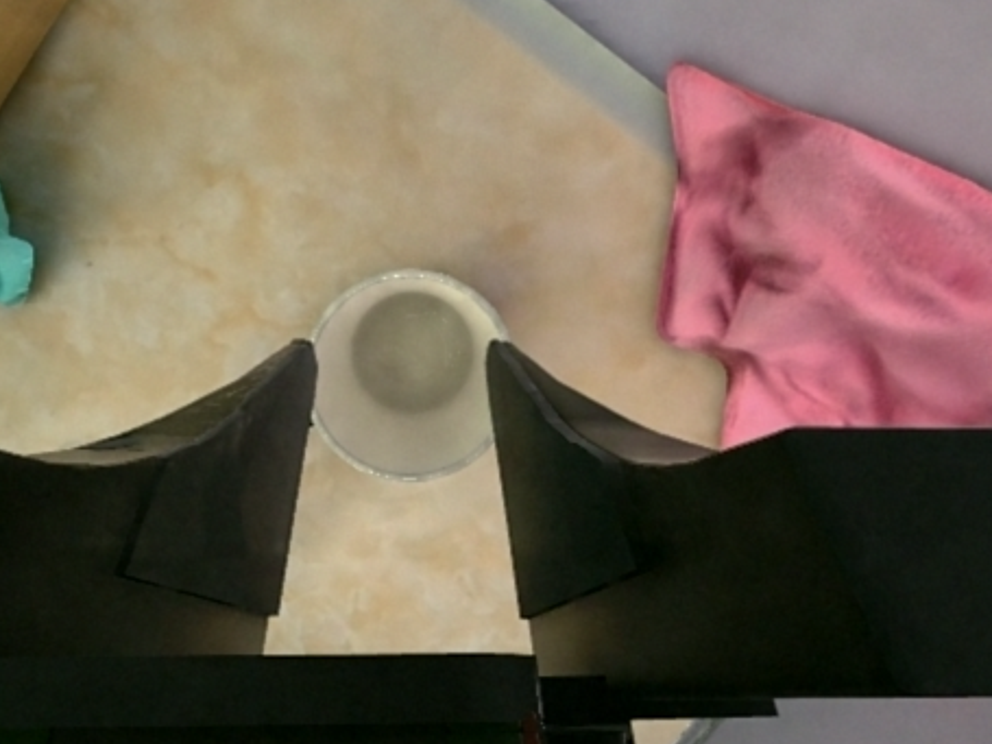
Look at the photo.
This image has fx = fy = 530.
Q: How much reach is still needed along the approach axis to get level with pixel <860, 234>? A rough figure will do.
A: ~10cm
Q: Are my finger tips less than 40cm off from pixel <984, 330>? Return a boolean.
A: True
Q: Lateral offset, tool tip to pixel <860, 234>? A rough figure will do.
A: 21cm right
